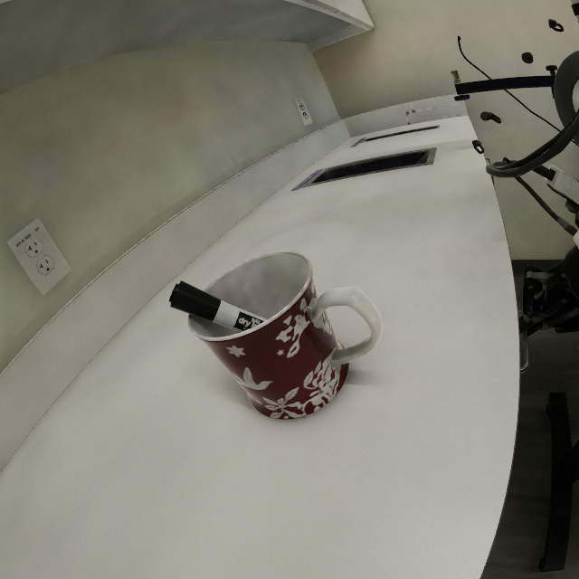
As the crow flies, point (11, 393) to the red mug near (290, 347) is 49.5 cm.
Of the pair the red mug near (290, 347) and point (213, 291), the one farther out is point (213, 291).
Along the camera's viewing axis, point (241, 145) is 75.2 cm out.
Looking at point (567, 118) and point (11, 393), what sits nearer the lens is point (567, 118).
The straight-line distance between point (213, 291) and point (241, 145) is 67.5 cm.
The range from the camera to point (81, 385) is 36.9 cm.
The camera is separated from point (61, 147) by 38.0 cm.
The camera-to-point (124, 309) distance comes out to 48.7 cm.
